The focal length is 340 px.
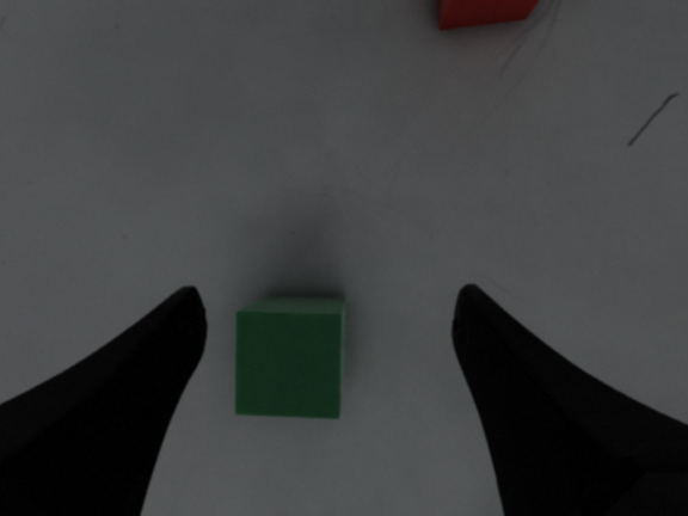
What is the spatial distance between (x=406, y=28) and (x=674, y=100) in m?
0.16

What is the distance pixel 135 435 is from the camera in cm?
8.4

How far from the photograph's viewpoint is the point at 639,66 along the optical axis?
0.643 ft

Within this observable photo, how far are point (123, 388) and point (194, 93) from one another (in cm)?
18.7

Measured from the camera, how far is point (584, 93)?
0.20 m

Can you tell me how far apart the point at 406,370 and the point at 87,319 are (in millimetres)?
203

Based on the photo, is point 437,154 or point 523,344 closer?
point 523,344

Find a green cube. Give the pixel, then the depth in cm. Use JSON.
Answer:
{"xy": [280, 356], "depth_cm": 15.9}

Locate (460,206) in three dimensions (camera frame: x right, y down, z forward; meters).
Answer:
(0.069, -0.031, 0.202)

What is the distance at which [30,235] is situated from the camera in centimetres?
21.4

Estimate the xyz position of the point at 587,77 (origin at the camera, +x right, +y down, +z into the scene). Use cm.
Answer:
(14.1, -10.5, 19.7)

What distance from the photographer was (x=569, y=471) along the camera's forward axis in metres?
0.06

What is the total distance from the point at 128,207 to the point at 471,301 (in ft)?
0.69

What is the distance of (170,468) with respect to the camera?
215 mm

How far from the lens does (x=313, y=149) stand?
0.672 ft

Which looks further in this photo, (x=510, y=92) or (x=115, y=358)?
(x=510, y=92)

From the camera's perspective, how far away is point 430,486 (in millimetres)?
208
